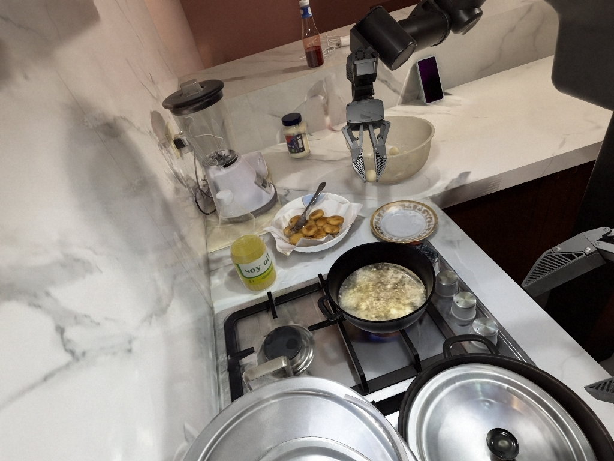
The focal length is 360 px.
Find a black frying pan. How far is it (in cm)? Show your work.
Pixel: (380, 288)
Endpoints: (330, 267), (431, 297)
Apparent size = sqrt((431 - 330)**2 + (297 - 267)**2) = 105 px
Actual size ~ 17.9 cm
Depth = focal length * actual size / apparent size = 360 * 17.9 / 105 = 61.4 cm
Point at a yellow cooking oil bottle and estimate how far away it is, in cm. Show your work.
Pixel: (264, 275)
Endpoints: (230, 253), (262, 239)
Apparent size = sqrt((262 - 230)**2 + (253 - 239)**2) = 35 px
Actual size ~ 7.3 cm
Depth = focal length * actual size / apparent size = 360 * 7.3 / 35 = 75.1 cm
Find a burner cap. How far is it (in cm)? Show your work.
Pixel: (285, 342)
Endpoints: (263, 343), (302, 343)
Apparent size = 302 - 263 = 39 px
Actual size ~ 7.5 cm
Depth = focal length * actual size / apparent size = 360 * 7.5 / 39 = 69.2 cm
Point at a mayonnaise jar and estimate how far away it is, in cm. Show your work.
Pixel: (297, 131)
Endpoints: (293, 125), (301, 158)
Apparent size = sqrt((301 - 293)**2 + (158 - 125)**2) = 34 px
Actual size ~ 11.6 cm
Depth = focal length * actual size / apparent size = 360 * 11.6 / 34 = 122.8 cm
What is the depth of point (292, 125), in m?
1.146
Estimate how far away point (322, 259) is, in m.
0.834
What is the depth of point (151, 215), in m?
0.619
